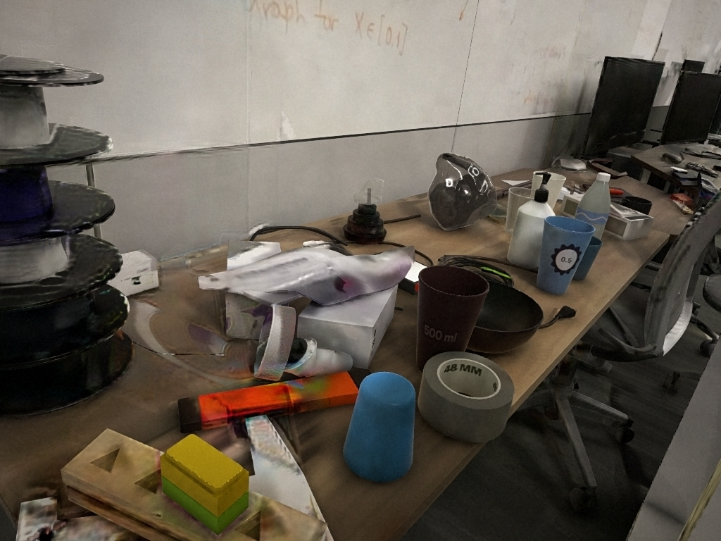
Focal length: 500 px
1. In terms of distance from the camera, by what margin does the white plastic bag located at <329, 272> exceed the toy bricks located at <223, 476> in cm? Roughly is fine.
I'd say 37 cm.
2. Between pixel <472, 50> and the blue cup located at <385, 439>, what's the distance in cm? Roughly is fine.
They're about 130 cm apart.
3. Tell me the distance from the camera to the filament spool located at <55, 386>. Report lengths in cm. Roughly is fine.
Somewhere near 58 cm.
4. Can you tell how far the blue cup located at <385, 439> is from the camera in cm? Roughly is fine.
It's 49 cm away.
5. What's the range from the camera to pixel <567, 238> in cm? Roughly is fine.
About 89 cm.
